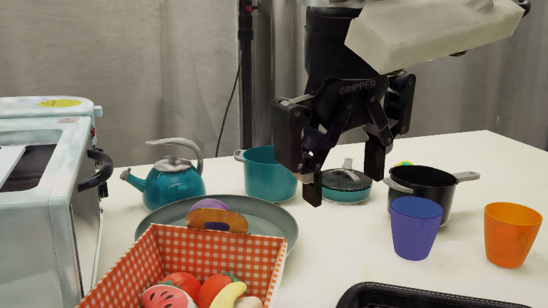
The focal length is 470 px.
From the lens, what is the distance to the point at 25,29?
51.81 inches

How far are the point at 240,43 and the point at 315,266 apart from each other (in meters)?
0.603

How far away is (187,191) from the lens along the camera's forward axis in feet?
2.796

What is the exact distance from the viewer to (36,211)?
0.429 metres

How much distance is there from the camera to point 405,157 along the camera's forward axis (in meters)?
1.171

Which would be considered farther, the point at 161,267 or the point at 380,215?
the point at 380,215

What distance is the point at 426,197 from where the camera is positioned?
776mm

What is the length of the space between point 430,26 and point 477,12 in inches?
1.83

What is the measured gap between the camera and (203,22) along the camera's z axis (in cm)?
149.1

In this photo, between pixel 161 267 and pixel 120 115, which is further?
pixel 120 115

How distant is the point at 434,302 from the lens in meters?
0.590

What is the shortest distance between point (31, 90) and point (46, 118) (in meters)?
0.779

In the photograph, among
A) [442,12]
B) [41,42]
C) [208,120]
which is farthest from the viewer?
[208,120]

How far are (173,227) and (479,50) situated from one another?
1706mm

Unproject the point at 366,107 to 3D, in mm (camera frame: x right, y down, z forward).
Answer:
(79, -40, 404)

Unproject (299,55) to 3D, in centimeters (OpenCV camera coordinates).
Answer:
(8.9, -34.8, 165.9)

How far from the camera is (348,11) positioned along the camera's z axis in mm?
343
